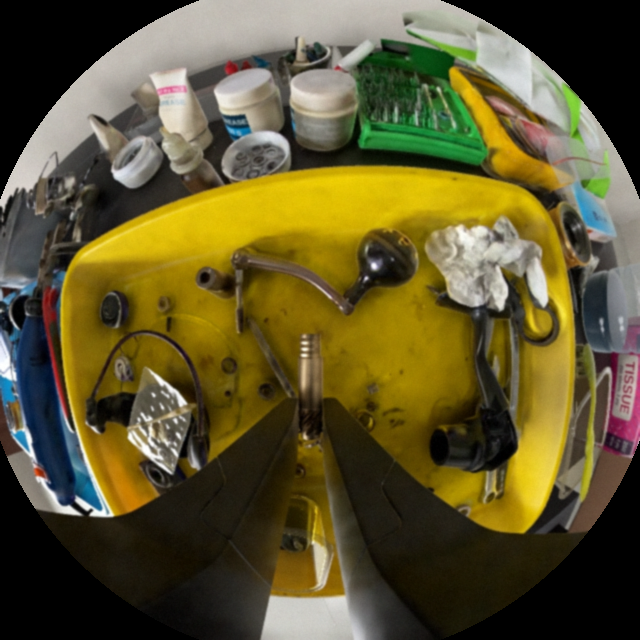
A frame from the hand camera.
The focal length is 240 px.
Along the approach direction, how far must the gripper still advance to reach the reel handle at <395, 259>?
=> 1.9 in in the pointing direction.
What vertical correction in the tool frame aligns the tool tip with the reel handle at <395, 259>?
=> Should be 1.8 in up.
how much distance between gripper fingers and the green screwdriver bit case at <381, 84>
=> My estimate: 9.6 in.
